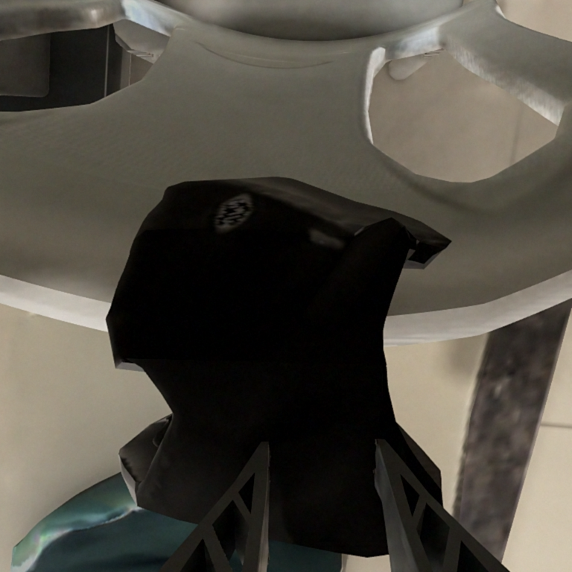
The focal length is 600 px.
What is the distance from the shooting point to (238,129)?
37.0 cm

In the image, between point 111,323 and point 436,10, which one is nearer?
point 111,323

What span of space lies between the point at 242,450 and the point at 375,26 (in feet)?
2.007

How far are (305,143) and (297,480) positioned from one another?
264 millimetres

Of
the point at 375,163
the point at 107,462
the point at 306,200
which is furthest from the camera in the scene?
the point at 107,462

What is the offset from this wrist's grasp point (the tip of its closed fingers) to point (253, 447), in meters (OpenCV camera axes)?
(-0.014, -0.004, 0.000)

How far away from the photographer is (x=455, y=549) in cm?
8.9

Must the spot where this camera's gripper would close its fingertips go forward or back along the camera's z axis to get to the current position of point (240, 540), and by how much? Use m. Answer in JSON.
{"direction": "back", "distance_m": 0.020}

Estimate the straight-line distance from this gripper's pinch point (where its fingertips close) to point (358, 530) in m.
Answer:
0.016

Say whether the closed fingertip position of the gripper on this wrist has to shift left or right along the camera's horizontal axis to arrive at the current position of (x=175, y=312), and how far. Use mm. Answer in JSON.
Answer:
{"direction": "left", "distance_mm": 30}

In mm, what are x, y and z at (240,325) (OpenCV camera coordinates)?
(-9, 8, 121)

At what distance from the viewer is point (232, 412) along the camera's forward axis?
11.9cm

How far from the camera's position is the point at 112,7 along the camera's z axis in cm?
56.4

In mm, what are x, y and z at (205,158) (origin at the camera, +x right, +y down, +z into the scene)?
(-43, -68, 321)

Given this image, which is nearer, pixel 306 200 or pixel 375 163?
pixel 306 200

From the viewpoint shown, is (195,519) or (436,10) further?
(436,10)

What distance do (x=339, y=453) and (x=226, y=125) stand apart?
29.2cm

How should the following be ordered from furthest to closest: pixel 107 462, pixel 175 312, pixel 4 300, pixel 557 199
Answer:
pixel 107 462 → pixel 557 199 → pixel 4 300 → pixel 175 312

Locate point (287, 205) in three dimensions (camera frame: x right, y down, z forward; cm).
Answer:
(0.1, -2.2, 16.5)

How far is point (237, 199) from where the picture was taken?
0.168 m

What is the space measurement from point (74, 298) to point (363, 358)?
0.130 metres

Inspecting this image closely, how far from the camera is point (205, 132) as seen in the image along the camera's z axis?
1.168 ft

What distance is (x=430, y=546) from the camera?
0.331ft

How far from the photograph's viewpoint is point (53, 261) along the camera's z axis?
21.3 centimetres

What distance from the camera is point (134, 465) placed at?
0.458 feet

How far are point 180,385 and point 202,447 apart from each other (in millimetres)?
16

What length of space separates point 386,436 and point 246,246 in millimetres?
54
